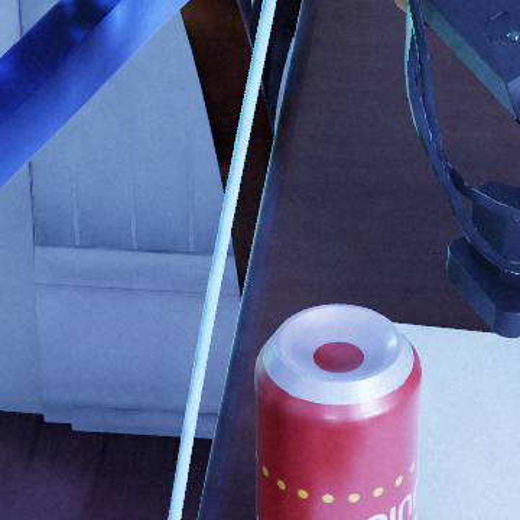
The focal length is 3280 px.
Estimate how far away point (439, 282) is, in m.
1.541
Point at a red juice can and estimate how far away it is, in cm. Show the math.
Location: (345, 449)
Endpoints: (256, 412), (420, 412)
Apparent span = 420 - 256 = 164 px
Physical span ≈ 6.5 cm
Depth = focal length · physical span / apparent span = 3280 · 6.5 / 164 = 130.0 cm
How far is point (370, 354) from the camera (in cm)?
129.2
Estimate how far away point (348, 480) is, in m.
1.287
